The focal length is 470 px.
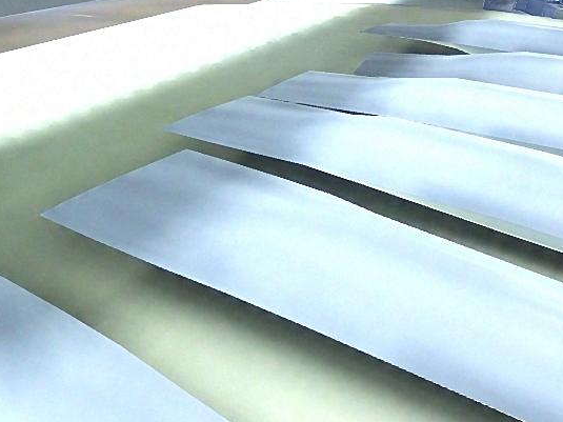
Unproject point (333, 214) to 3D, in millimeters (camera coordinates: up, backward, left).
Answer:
(-1, -110, -12)

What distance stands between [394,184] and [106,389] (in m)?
0.102

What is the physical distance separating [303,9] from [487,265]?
474 mm

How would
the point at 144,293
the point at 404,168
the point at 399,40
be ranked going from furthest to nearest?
the point at 399,40 > the point at 404,168 > the point at 144,293

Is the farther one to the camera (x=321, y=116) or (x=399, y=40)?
(x=399, y=40)

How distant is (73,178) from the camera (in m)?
0.175

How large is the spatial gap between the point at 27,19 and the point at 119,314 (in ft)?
2.387

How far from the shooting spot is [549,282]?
0.306ft

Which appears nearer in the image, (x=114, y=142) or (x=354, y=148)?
(x=354, y=148)

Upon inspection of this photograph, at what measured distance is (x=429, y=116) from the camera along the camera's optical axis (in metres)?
0.191

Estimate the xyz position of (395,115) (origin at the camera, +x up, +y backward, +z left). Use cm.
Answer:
(3.9, -19.4, -4.7)

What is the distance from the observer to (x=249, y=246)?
0.108 metres

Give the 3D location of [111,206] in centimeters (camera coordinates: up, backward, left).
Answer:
(0.1, -12.8, 4.7)

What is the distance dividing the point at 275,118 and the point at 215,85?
0.102 metres

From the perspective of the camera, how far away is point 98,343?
89 millimetres

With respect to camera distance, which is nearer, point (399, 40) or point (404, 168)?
point (404, 168)

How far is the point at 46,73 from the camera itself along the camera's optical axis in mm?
323

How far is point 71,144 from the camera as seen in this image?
0.201m

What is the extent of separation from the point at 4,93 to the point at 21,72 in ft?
0.198

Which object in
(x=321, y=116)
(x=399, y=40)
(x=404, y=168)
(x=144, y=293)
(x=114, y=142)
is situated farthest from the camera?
(x=399, y=40)

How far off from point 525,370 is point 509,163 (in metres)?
0.074

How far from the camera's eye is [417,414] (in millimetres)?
96

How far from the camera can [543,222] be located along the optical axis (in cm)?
13.1
